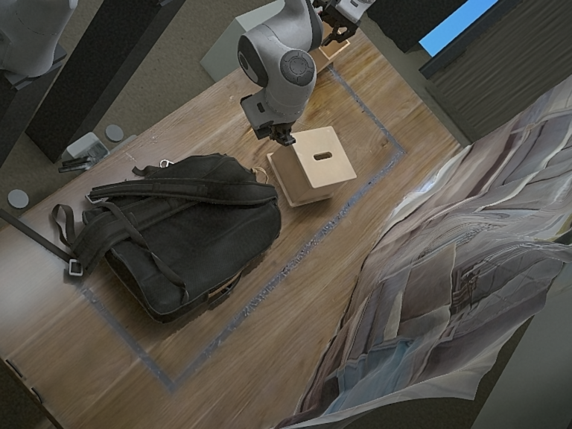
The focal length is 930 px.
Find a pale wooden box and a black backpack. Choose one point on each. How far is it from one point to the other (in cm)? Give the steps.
Pale wooden box: at (308, 186), depth ~ 222.8 cm
Black backpack: at (198, 240), depth ~ 204.0 cm
Offset across the image ~ 27.6 cm
Depth offset = 222.8 - 204.0 = 18.8 cm
Total distance = sqrt(offset across the image**2 + depth offset**2) = sqrt(27.6**2 + 18.8**2) = 33.4 cm
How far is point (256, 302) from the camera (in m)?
2.115
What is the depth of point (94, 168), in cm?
204.6
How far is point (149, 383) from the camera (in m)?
1.890
